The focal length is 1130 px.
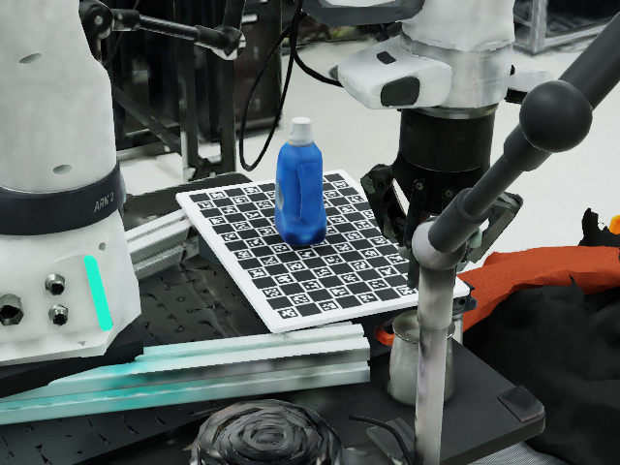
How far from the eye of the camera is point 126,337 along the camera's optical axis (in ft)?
3.252

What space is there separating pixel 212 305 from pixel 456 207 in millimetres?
472

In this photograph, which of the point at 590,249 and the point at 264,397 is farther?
the point at 590,249

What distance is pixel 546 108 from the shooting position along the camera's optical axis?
0.573m

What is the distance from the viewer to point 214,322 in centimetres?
111.5

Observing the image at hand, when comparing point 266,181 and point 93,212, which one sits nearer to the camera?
point 93,212

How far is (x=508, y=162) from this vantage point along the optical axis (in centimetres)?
63.3

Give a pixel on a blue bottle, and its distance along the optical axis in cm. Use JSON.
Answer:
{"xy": [292, 175], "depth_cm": 112.5}

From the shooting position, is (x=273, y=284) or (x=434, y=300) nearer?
(x=434, y=300)

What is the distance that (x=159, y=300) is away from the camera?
3.779ft

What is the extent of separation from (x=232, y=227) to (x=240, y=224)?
1.1 cm

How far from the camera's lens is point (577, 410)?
1301 millimetres

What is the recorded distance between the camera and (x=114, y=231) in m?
0.986

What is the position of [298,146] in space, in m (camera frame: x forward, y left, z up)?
(1.122, 0.011, 0.085)

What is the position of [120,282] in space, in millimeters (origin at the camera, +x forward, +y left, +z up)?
(998, 167, -44)

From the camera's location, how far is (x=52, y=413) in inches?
38.36

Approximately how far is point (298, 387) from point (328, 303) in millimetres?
90

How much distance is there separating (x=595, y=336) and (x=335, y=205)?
14.50 inches
